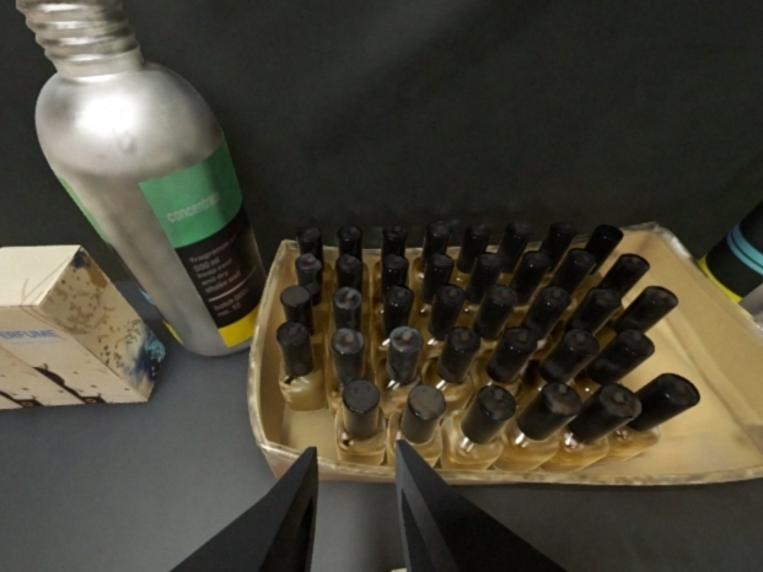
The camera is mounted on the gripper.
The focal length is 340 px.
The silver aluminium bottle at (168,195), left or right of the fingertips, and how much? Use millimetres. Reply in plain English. The left/right displacement of the silver aluminium bottle at (168,195) relative to the tool tip is 76 mm left.
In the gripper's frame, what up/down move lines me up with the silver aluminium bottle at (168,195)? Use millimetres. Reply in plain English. The up/down move of the end effector in its own frame that lines it up with the silver aluminium bottle at (168,195) is 82 mm up.
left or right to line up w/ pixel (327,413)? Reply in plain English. To line up with pixel (327,413), the gripper must shift left.
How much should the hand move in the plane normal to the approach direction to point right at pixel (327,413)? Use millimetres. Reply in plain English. The in-plane displacement from the gripper axis to pixel (327,413) amounts to 17 mm left and 39 mm down.
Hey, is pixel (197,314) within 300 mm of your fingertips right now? yep
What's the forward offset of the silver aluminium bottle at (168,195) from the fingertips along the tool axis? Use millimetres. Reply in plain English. Only counting the approach direction, the silver aluminium bottle at (168,195) is forward of the fingertip plane by 59 mm.
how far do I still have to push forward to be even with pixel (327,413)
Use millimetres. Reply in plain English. Projected onto the approach axis, the distance from the fingertips to pixel (327,413) comes to 80 mm.
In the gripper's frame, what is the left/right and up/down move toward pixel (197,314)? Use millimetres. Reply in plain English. To center pixel (197,314) on the tool axis, the gripper moves 89 mm left and 19 mm up.
